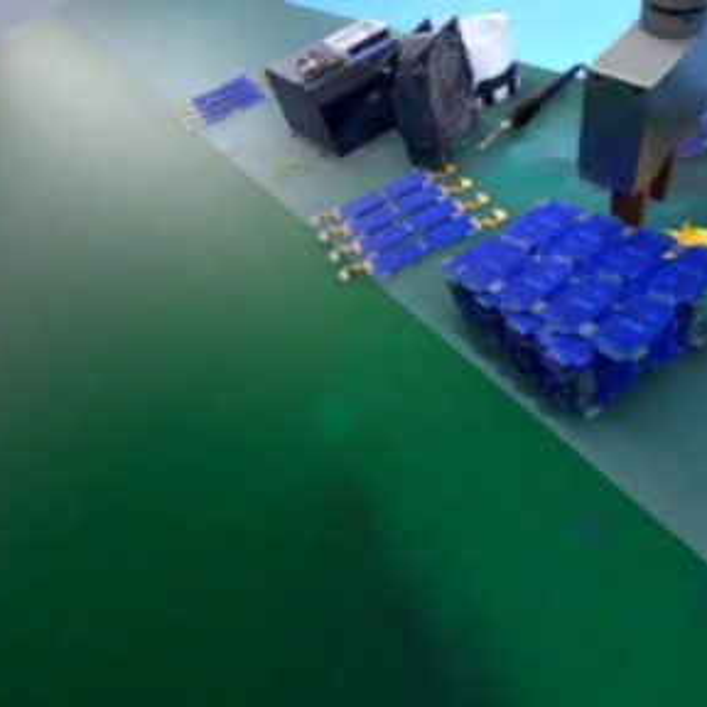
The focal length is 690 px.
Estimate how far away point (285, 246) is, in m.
0.74
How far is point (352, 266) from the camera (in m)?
0.67
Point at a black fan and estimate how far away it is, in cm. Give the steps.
Pixel: (435, 109)
Edge pixels: (418, 25), (446, 159)
Size in the image = sqrt((446 - 418)^2 + (159 - 25)^2) = 137 px
Real size ≈ 14.7 cm
Distance from the camera = focal length * real size / size in the image = 690 * 14.7 / 137 = 74.0 cm
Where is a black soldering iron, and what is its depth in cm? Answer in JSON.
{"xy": [516, 116], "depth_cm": 76.3}
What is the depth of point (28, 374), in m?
0.70
